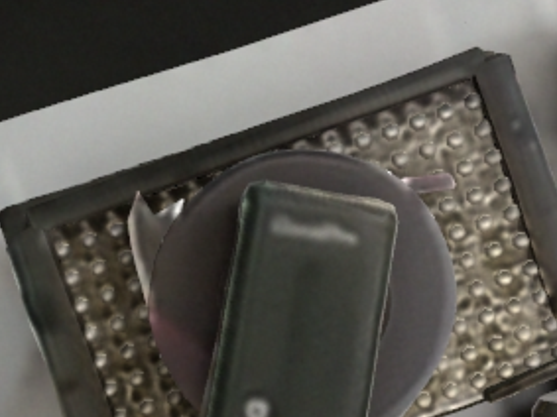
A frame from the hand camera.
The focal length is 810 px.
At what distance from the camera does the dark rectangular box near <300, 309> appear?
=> ~7.0 inches.
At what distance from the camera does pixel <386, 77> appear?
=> ~10.8 inches.
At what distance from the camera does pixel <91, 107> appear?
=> ~10.7 inches.
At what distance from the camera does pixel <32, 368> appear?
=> ~10.8 inches.
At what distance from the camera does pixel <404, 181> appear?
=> ~8.1 inches.
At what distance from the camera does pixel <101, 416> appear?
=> ~8.4 inches.
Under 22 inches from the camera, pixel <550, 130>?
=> Yes.
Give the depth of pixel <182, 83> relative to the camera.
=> ~10.8 inches.
